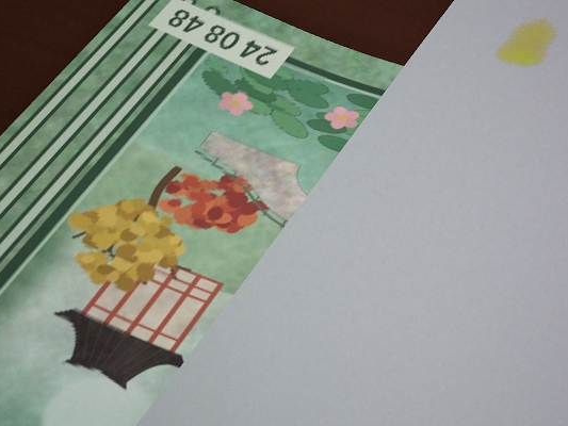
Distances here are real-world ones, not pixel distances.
What's the straight distance from point (340,171) over to point (163,252)? Tell me briefly.
The estimated distance from point (163,252) to point (340,171) is 63 mm.
For this image, determine the depth of point (476,414). Tell me briefly.
Measured from the camera, point (476,414) is 399 mm away.
Point (315,94) — depth? Tell me briefly.
From the lens, point (315,94) is about 541 mm away.
camera to point (11,384) distance pls
Use a full sentence.
Relative to the camera, point (11,384) sits at a depth of 447 mm.
